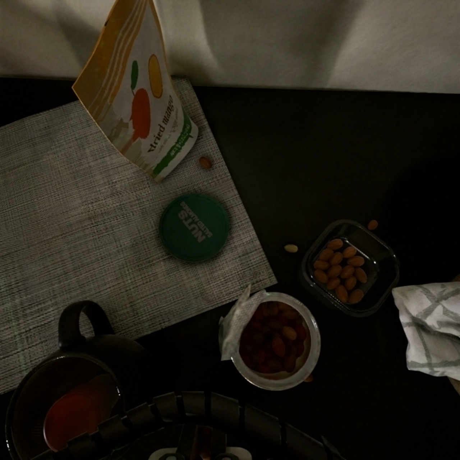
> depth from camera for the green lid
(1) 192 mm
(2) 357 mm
(2) 357 mm
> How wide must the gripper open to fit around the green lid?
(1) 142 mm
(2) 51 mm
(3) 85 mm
(3) 85 mm
